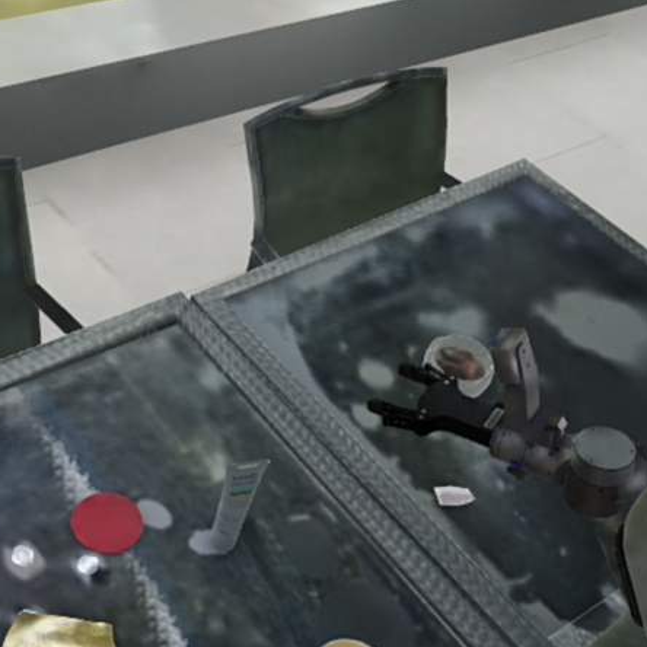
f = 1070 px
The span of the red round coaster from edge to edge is 0.1m.
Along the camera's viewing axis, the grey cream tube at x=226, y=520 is 1.3m out.
